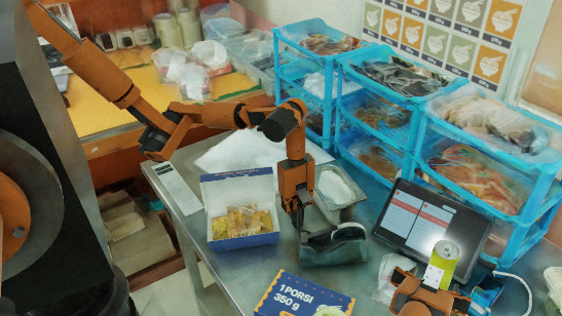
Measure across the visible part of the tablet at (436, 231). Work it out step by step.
Actual span ≈ 24.4 cm
Edge pixels: (383, 206), (481, 252)
Apparent span = sqrt((481 - 383)^2 + (252 - 206)^2) = 108 px
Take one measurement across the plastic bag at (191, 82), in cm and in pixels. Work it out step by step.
Actual span ≈ 12.7 cm
Edge pixels: (176, 86), (209, 78)
Apparent span = sqrt((209 - 176)^2 + (86 - 78)^2) = 34 px
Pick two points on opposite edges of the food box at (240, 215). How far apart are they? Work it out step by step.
Actual span ≈ 18.9 cm
Edge pixels: (235, 170), (245, 247)
Apparent span = sqrt((245 - 235)^2 + (247 - 170)^2) = 78 px
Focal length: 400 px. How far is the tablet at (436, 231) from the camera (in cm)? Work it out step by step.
Distance = focal length * actual span / apparent span = 400 * 24.4 / 108 = 90.4 cm
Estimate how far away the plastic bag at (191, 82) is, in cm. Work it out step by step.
Distance = focal length * actual span / apparent span = 400 * 12.7 / 34 = 149.4 cm
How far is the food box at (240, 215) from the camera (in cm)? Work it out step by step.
Distance = focal length * actual span / apparent span = 400 * 18.9 / 78 = 96.9 cm
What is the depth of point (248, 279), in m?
0.908
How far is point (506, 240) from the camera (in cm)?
98.9
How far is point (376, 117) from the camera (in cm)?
118.4
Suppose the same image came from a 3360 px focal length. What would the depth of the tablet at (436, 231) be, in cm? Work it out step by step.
Distance = focal length * actual span / apparent span = 3360 * 24.4 / 108 = 759.1 cm
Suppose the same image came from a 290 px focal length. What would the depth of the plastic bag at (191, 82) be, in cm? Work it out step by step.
Distance = focal length * actual span / apparent span = 290 * 12.7 / 34 = 108.3 cm
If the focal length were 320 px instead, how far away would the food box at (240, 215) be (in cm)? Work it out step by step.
Distance = focal length * actual span / apparent span = 320 * 18.9 / 78 = 77.5 cm
